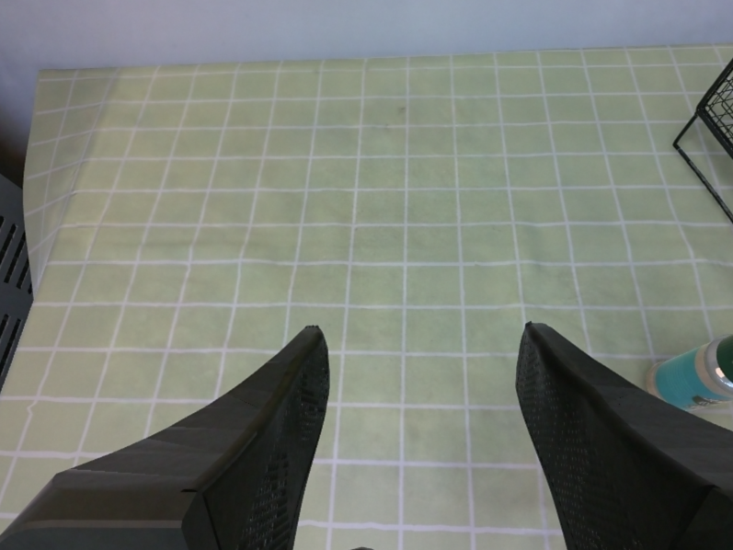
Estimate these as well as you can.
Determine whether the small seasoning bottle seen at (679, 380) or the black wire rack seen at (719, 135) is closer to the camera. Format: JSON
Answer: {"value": "small seasoning bottle"}
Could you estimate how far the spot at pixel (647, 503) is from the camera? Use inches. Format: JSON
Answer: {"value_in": 2}
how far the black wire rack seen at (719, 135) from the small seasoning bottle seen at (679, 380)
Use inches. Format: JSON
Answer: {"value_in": 9}
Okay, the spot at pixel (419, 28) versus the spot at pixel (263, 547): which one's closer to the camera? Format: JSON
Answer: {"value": "spot at pixel (263, 547)"}
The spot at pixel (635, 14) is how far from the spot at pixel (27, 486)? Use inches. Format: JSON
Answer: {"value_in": 26}
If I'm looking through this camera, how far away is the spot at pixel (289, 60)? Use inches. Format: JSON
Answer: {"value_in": 19}
